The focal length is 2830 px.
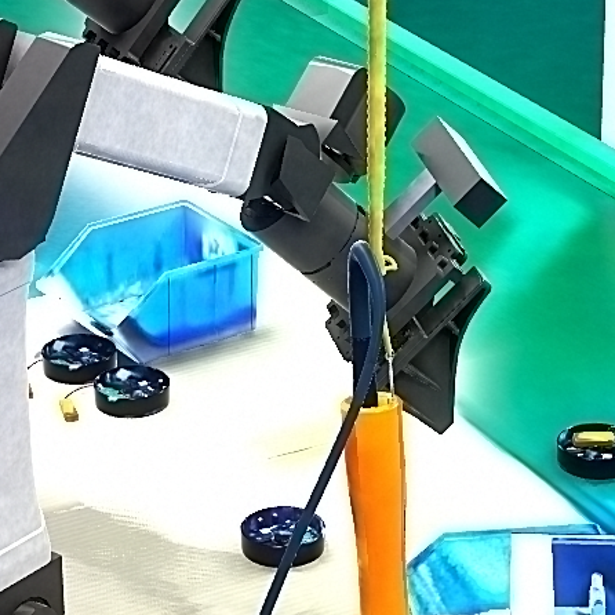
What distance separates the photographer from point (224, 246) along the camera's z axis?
222.0 centimetres

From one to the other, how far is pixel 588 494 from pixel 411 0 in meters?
1.066

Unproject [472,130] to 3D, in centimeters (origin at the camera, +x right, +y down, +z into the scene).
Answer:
(15.1, -16.3, 260.3)

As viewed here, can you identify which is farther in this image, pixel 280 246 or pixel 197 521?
pixel 197 521

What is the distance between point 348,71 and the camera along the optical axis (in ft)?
5.716

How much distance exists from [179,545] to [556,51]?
1030 millimetres

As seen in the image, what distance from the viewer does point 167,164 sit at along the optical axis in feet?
5.261

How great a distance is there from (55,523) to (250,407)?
0.215 m

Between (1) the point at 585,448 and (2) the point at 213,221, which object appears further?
(2) the point at 213,221

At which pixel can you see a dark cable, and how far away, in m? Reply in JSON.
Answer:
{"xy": [370, 276], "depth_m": 1.523}

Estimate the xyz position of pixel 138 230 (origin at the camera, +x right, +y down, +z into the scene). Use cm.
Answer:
(-13.4, -6.1, 224.1)

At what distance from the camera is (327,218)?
1737 millimetres

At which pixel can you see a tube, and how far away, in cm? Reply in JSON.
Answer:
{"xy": [371, 523], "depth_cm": 160.3}

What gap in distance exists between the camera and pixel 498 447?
203.6cm

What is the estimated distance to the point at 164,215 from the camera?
2251 millimetres

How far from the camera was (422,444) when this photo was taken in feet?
6.661

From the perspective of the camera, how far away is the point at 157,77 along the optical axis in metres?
1.584

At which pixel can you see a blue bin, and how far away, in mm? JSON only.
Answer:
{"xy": [128, 299], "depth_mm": 2255}

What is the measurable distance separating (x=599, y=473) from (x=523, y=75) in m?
0.817

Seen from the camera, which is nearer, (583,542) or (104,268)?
(583,542)
